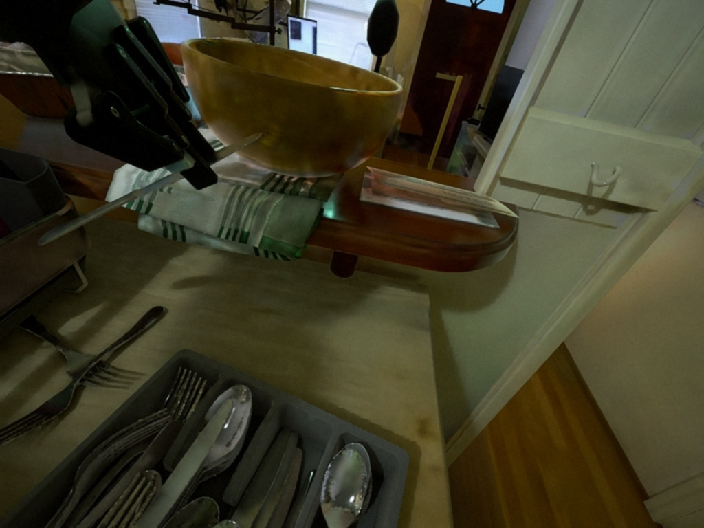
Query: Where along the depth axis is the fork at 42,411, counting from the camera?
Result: Close to 300 mm.
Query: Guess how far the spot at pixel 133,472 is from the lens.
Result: Roughly 258 mm from the viewpoint.
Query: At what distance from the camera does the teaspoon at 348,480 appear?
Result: 266 mm from the camera.
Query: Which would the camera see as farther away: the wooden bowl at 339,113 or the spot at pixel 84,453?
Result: The wooden bowl at 339,113, by depth.
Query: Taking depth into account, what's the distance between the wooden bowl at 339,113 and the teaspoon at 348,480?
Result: It's about 351 mm.
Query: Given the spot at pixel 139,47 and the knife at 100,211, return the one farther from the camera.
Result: Probably the knife at 100,211.
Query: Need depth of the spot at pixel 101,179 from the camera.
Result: About 377 mm.
